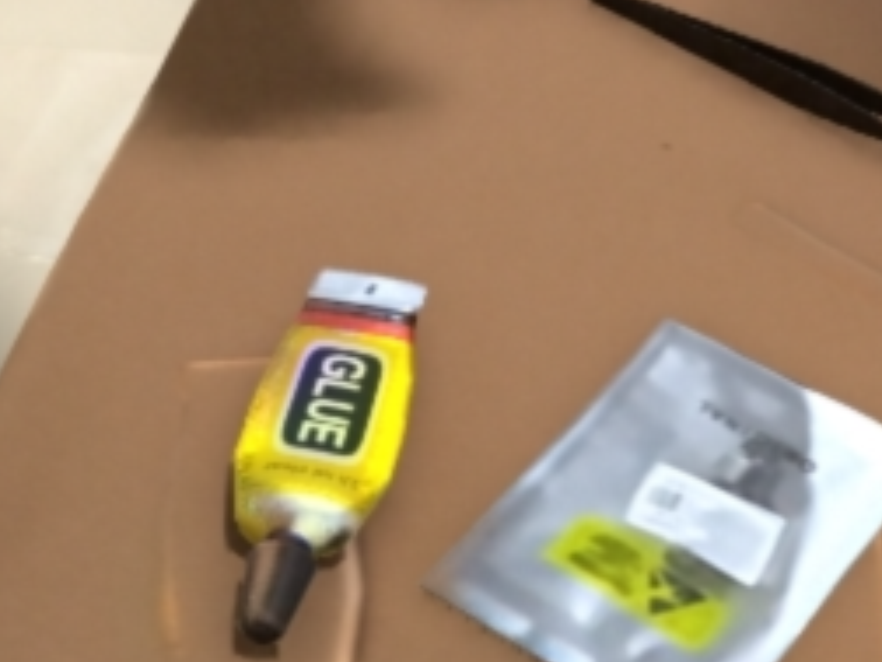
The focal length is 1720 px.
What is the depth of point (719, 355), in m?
0.39
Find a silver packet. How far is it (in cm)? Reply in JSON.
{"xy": [614, 562], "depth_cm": 33.8}
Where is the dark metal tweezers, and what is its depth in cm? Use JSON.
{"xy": [827, 92], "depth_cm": 45.6}
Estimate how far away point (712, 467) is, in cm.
35.8
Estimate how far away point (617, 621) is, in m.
0.33
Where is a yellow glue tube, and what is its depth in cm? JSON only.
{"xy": [309, 408], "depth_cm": 36.1}
